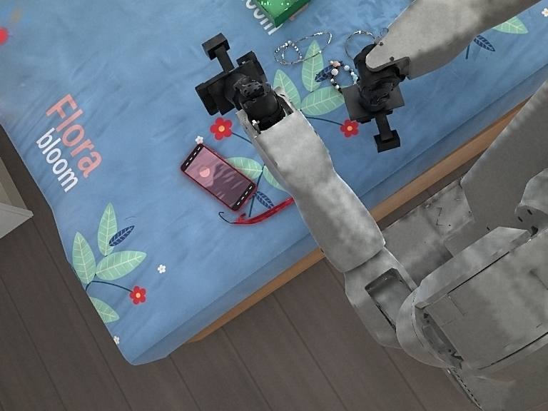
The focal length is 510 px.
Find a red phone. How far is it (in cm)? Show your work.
Position in the image: (209, 172)
Endpoints: (189, 154), (248, 200)
Apparent size = √((248 - 189)² + (200 - 154)²) = 75 px
Physical size ≈ 16.5 cm
Depth = focal length · physical size / apparent size = 510 · 16.5 / 75 = 112.2 cm
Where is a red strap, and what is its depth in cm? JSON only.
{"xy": [248, 221], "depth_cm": 105.9}
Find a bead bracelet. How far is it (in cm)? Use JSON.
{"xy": [354, 78], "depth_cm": 106.7}
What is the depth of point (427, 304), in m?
0.489
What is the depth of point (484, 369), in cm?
44.3
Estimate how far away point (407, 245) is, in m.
1.301
